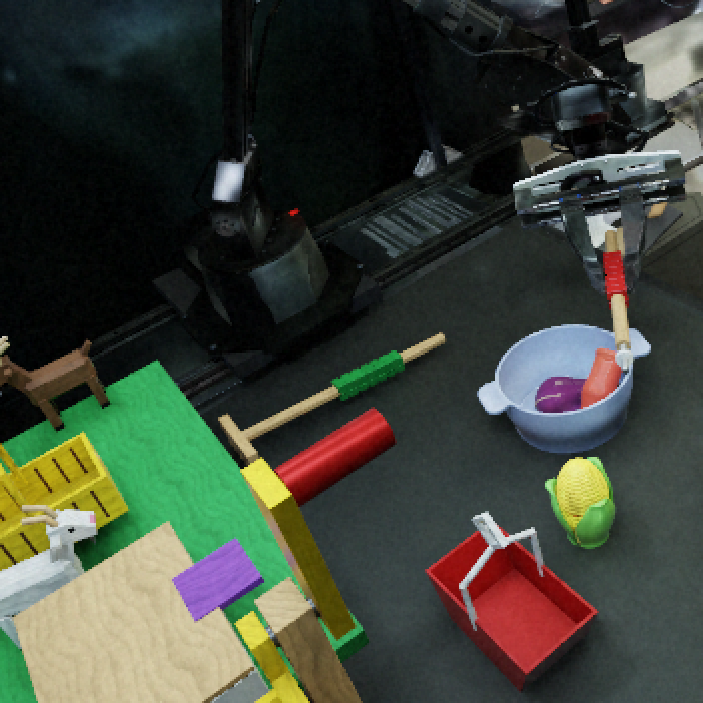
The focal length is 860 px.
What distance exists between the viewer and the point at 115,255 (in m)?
1.11

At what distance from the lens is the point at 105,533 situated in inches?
23.34

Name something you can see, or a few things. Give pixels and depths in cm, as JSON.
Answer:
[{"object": "brown goat", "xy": [63, 373], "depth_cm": 68.7}, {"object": "rake", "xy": [399, 359], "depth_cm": 87.5}, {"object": "bucket", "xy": [537, 603], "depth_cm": 61.8}, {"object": "white box", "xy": [177, 677], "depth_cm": 42.5}, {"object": "rod", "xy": [617, 297], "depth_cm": 67.5}]

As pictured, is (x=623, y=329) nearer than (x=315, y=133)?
Yes

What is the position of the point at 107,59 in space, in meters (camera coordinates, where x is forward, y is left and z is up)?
(1.049, 0.286, 0.349)

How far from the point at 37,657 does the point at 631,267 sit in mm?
503

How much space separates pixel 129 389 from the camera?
2.370 feet

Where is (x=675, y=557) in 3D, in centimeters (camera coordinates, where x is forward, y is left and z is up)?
(61.3, -23.9, -15.2)

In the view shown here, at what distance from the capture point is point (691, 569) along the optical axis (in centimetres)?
60.1

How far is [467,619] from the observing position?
0.59 meters

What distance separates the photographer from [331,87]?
1.11 metres

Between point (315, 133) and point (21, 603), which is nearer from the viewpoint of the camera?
point (21, 603)

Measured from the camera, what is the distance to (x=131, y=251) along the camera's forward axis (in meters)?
1.13

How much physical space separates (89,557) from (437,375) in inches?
15.57

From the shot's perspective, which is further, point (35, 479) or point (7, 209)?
point (7, 209)

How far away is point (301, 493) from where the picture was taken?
30.8 cm

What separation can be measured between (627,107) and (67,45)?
707mm

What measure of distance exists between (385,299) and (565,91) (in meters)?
0.40
